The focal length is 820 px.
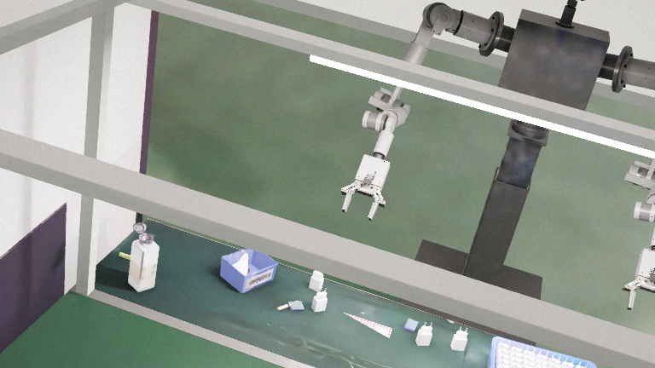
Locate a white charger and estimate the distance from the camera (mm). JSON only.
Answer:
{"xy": [421, 336], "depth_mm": 2459}

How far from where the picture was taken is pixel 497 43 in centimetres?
290.6

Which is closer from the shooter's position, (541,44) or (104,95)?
(104,95)

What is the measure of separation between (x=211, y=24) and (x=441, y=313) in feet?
5.592

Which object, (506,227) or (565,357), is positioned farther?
(506,227)

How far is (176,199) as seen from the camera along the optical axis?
50.17 inches

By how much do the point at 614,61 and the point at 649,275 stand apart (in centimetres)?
77.2

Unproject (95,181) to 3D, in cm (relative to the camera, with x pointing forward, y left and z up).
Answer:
(127.7, 36.2, 0.5)

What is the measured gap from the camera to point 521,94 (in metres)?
2.026

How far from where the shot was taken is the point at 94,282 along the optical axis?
2.401 meters

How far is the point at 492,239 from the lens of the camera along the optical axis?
10.653 ft

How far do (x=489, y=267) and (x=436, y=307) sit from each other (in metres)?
2.167

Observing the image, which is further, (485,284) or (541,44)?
(541,44)

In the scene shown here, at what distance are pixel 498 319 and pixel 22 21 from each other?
1.165m

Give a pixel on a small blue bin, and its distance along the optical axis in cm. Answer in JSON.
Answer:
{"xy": [261, 264], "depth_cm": 264.5}

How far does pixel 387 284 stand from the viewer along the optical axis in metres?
1.202

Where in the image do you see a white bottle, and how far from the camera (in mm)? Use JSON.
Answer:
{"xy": [143, 276], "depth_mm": 2421}

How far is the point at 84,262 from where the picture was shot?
233.3 centimetres

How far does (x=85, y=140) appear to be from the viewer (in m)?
2.160

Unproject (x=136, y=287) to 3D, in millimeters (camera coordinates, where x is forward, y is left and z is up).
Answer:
(2441, 569, -308)
